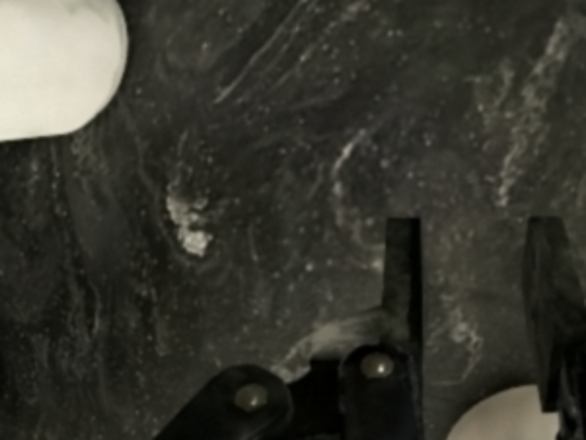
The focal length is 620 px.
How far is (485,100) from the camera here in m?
0.213

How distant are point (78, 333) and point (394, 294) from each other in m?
0.239

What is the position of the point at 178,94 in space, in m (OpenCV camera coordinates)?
(-0.050, -0.052, 0.258)

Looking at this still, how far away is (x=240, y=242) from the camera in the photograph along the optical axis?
10.22 inches

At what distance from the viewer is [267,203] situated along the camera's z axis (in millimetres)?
252

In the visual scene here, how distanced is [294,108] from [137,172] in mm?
81

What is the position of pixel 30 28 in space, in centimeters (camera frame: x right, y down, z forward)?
(-9.4, -6.4, 19.7)

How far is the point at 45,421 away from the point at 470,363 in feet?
0.794

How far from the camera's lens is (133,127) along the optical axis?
0.269 metres

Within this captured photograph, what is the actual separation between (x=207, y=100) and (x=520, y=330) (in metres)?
0.157

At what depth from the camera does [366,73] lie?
0.746ft

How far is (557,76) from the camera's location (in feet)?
0.663

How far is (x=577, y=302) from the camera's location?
9.9 cm

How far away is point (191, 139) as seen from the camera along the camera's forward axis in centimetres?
25.9

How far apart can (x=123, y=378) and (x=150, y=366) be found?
2.0cm

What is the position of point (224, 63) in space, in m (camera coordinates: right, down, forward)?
(-0.029, -0.063, 0.248)

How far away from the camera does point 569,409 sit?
3.54 inches
